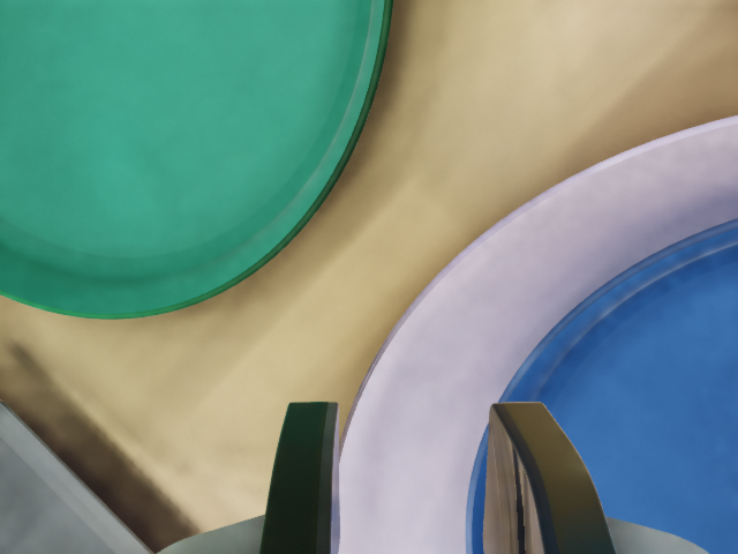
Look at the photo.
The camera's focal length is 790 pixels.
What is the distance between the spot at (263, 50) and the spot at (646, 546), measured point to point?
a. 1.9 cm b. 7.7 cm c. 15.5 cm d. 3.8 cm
c. 15.5 cm
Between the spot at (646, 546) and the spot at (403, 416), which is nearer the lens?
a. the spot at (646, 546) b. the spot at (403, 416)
a. the spot at (646, 546)
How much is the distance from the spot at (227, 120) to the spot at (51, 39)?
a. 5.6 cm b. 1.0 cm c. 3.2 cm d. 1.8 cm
a. 5.6 cm
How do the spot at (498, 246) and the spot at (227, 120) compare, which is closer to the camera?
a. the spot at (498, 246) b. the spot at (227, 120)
a. the spot at (498, 246)
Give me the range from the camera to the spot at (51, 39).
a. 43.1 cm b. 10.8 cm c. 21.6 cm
c. 21.6 cm
